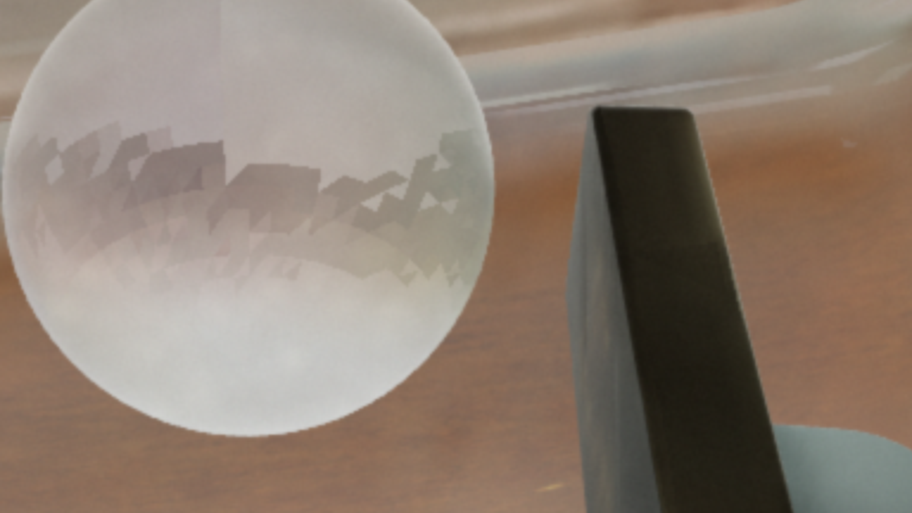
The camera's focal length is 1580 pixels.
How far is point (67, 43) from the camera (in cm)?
10.9
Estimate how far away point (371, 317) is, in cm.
10.3
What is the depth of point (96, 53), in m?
0.105
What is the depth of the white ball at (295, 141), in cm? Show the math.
True size ≈ 3.4 cm
Edge pixels: (73, 364), (422, 15)
Apparent size = √((422 - 73)² + (364 - 15)²) = 494 px
Depth = focal length × true size / apparent size = 1580 × 3.4 / 494 = 10.9 cm
